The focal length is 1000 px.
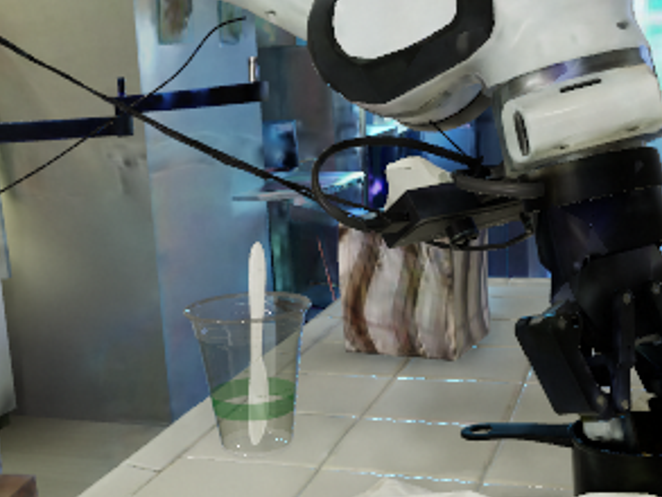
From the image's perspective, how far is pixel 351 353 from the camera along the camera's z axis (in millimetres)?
1000

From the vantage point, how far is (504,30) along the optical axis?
56.0cm

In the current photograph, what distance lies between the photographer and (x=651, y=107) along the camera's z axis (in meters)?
0.498

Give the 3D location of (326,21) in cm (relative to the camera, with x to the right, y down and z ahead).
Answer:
(-0.4, -12.7, 57.9)

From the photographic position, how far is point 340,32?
576 mm

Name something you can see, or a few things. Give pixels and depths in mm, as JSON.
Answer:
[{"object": "clear cup", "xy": [231, 360], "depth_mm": 703}]

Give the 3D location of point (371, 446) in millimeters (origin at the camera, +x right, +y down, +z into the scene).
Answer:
(30, 148, 744)

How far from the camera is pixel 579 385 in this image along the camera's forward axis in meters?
0.537

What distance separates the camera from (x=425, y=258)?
3.110ft

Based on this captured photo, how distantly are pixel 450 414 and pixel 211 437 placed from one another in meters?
0.193

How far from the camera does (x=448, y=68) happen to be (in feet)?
1.869

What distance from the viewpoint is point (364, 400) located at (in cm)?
85.1
